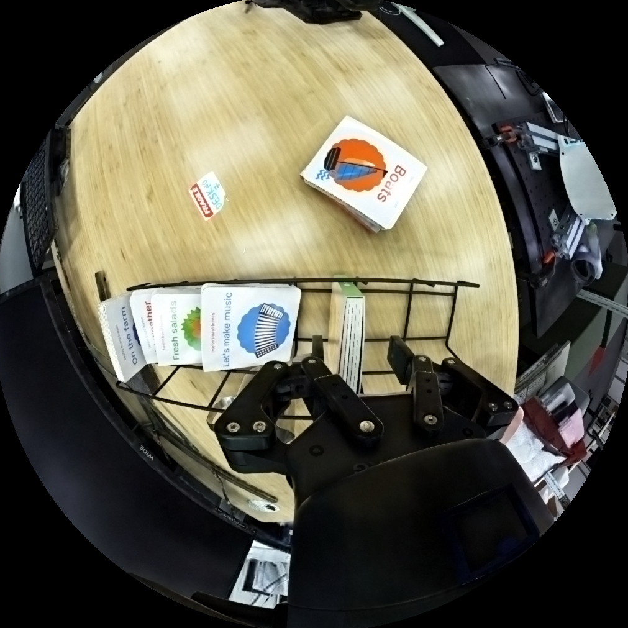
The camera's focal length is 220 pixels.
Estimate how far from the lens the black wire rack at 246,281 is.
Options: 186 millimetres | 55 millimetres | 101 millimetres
186 millimetres

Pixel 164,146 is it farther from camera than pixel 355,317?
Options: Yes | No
Yes

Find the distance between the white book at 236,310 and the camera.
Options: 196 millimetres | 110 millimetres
196 millimetres

